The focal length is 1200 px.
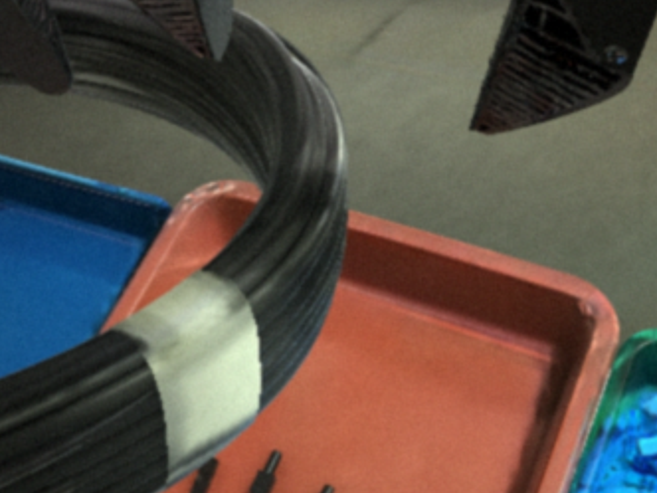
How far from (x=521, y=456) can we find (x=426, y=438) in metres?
0.052

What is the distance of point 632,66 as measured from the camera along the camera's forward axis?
0.238 metres

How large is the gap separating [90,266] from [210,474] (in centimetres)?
17.8

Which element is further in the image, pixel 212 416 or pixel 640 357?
pixel 640 357

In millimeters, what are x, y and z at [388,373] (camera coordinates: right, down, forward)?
(35, 73, 698)

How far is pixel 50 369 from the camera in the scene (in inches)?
9.42

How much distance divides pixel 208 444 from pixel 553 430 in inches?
15.93

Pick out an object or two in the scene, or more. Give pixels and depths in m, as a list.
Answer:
- black connector (266,478): 0.659 m

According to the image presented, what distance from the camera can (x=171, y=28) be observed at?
0.281 metres

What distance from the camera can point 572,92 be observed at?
0.830ft

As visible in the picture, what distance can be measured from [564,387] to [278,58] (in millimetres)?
380

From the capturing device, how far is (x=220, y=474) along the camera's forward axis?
67.5 centimetres

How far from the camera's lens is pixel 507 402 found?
0.678m

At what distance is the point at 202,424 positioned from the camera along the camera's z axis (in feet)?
0.853

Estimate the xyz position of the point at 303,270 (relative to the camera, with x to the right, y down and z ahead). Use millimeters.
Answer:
(-6, 6, 285)

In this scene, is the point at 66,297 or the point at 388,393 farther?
the point at 66,297

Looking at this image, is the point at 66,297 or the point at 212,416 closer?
the point at 212,416

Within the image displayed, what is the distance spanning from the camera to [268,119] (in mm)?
340
